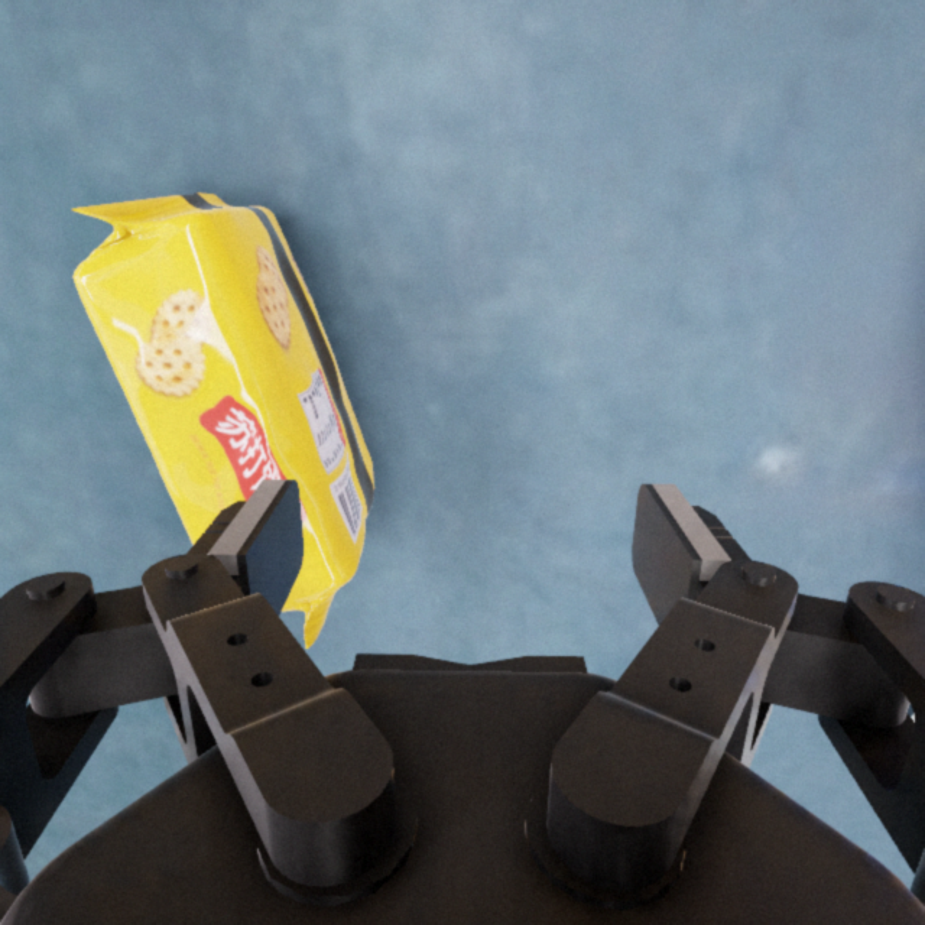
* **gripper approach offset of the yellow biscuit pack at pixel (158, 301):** 5.5cm
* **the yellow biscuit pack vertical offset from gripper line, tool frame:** Up: 4.1cm
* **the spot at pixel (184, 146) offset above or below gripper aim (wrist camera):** Up: 8.8cm
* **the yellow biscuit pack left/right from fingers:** Left: 8.9cm
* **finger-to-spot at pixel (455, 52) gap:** 18.7cm
